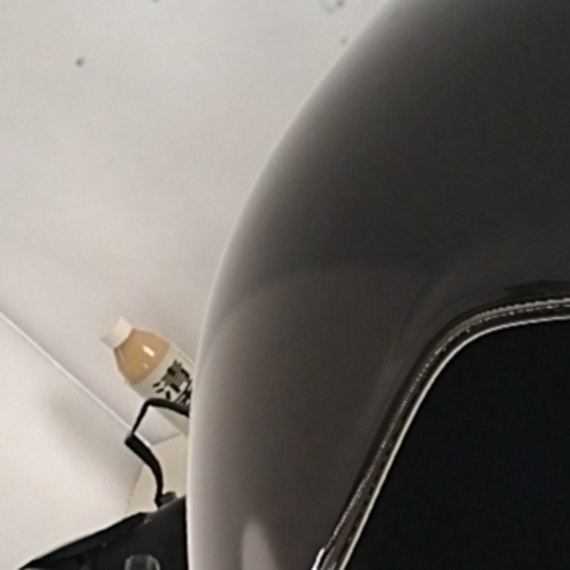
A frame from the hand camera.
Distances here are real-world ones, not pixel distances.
The distance separating the spot at pixel (63, 68) and the spot at pixel (46, 253) is roughly 22.0 centimeters.
Of the spot at pixel (63, 68) and the spot at pixel (57, 226), the one farther from the camera is the spot at pixel (57, 226).
The spot at pixel (128, 73) and the spot at pixel (57, 226) are 20.0 centimeters apart.
